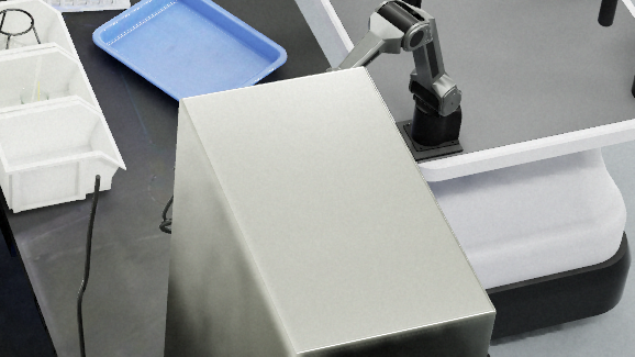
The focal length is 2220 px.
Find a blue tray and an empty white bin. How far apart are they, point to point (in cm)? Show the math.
Blue tray: pixel (153, 42), depth ≈ 466.1 cm
Empty white bin: pixel (52, 151), depth ≈ 439.6 cm
Gap across the image ≈ 28.9 cm
Depth gap = 466.1 - 439.6 = 26.5 cm
Straight-line distance = √(gap across the image² + depth gap²) = √(28.9² + 26.5²) = 39.2 cm
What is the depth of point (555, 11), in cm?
481.6
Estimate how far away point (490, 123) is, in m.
4.544
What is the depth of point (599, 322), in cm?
523.8
